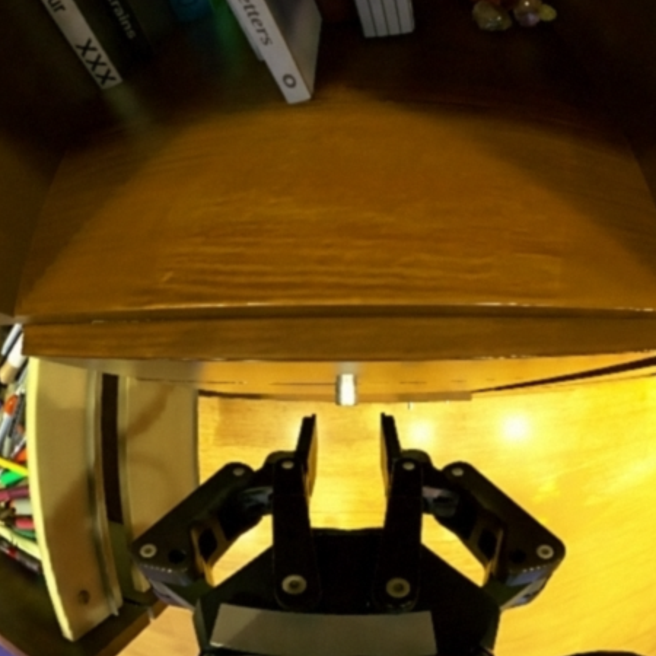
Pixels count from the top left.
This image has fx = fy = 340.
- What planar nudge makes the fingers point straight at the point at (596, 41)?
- 17 centimetres to the right; 25 centimetres up
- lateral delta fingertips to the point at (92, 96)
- 17 centimetres to the left
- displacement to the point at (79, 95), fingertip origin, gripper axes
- 17 centimetres to the left; 20 centimetres up; 2 centimetres forward
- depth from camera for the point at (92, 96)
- Roughly 14 centimetres
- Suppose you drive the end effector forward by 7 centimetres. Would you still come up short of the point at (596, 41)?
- Nope
